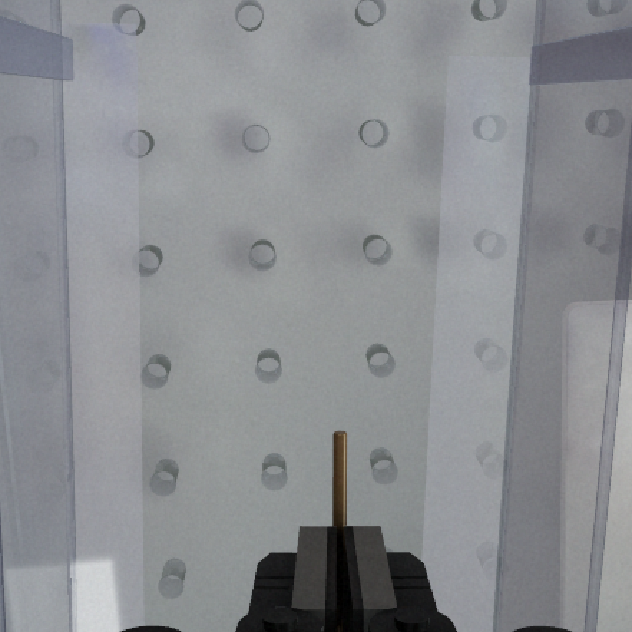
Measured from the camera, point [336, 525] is 19.0 cm away.
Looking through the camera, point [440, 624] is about 14.8 cm away.
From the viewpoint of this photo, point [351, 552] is 17.6 cm away.
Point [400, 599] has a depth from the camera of 16.7 cm.
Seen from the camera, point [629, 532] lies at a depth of 24.0 cm.
